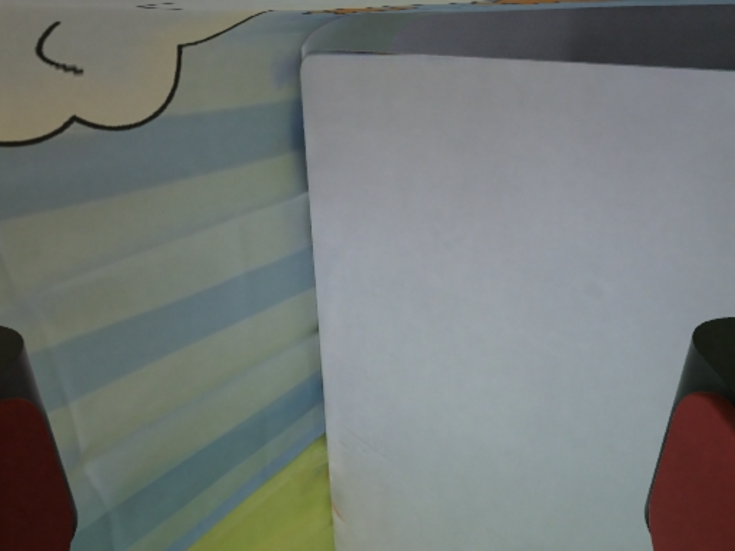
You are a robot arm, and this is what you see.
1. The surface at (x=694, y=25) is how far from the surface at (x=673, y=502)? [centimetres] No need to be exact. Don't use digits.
one hundred sixteen centimetres
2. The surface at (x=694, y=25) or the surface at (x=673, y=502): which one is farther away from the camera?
the surface at (x=694, y=25)
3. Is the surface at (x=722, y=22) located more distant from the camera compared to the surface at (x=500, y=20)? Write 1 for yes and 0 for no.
0
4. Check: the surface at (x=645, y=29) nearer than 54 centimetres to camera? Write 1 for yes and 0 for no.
0
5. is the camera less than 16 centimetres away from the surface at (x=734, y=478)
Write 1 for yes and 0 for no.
1
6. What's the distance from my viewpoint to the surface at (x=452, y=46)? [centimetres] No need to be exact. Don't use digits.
one hundred twenty-eight centimetres
